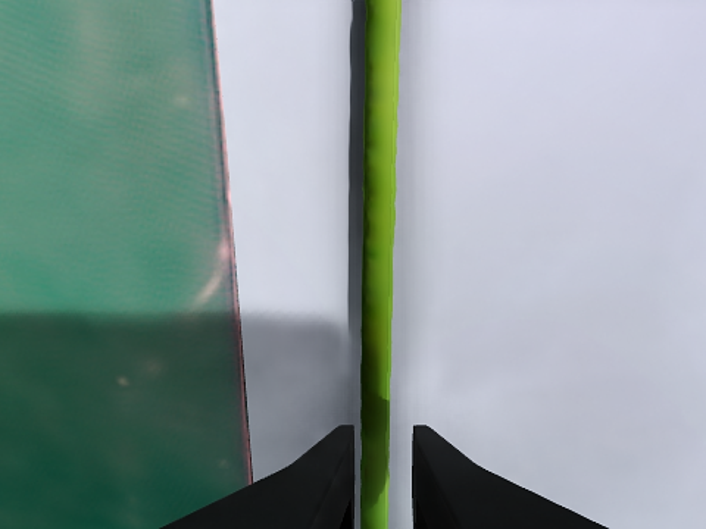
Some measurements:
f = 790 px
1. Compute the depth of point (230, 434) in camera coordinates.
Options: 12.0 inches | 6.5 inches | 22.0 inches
6.5 inches
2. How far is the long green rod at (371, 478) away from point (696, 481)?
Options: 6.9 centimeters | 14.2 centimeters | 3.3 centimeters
6.9 centimeters
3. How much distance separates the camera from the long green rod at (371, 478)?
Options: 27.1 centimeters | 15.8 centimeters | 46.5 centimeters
15.8 centimeters
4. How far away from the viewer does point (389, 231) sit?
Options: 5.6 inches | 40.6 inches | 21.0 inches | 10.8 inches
5.6 inches
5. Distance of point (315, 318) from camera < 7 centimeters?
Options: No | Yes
No
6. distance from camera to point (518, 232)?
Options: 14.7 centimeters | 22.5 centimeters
14.7 centimeters
